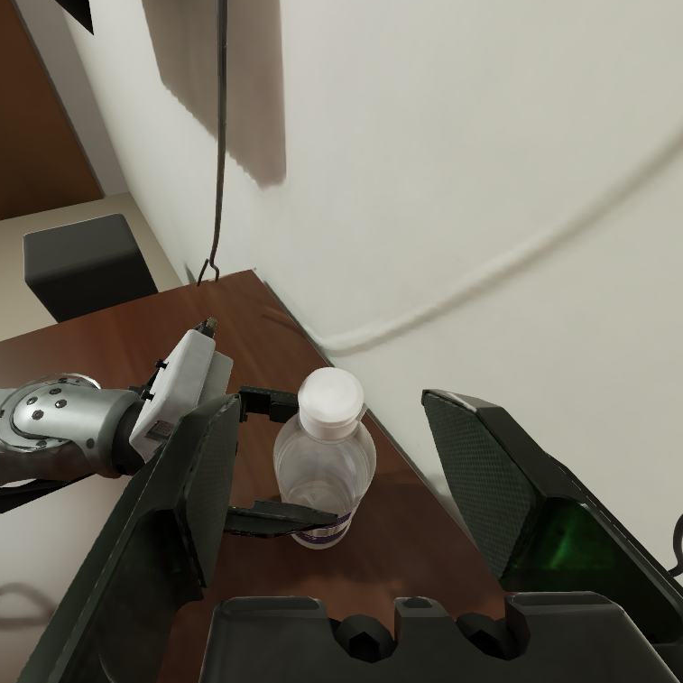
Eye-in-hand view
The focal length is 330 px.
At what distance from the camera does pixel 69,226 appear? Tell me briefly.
The depth is 1.028 metres.
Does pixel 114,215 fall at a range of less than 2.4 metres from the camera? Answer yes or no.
yes
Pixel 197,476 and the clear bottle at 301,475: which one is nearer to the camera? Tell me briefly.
I'd say pixel 197,476.
